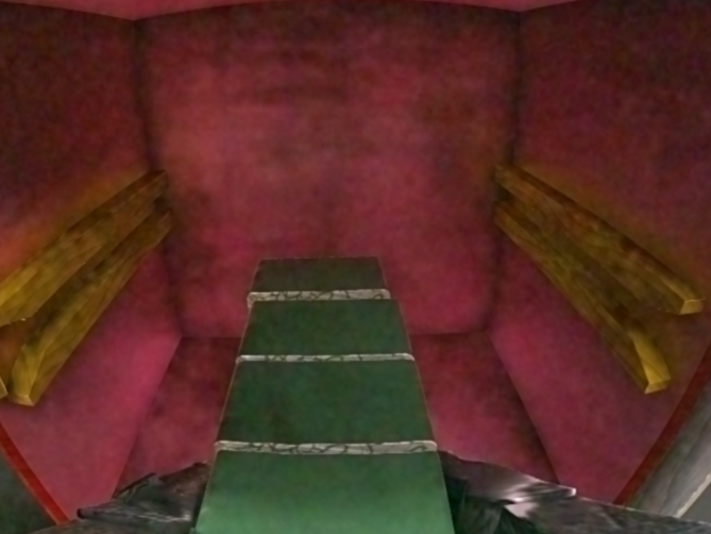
Q1. Give the depth of point (102, 2) relative to the camera.
a: 4 cm b: 8 cm c: 16 cm
A1. b

Q2. camera to point (327, 6) longer than camera to point (367, 434)?
a: No b: Yes
A2. b

Q3. At what distance from the camera does point (272, 307) appear?
a: 10 cm b: 5 cm
A3. a

Q4. Tell me which of point (601, 212) and point (400, 113) is more distant from the lens.
a: point (601, 212) b: point (400, 113)
A4. b

Q5. How much is the distance from point (601, 212) to point (400, 113)?
a: 5 cm b: 7 cm c: 2 cm d: 3 cm
A5. b

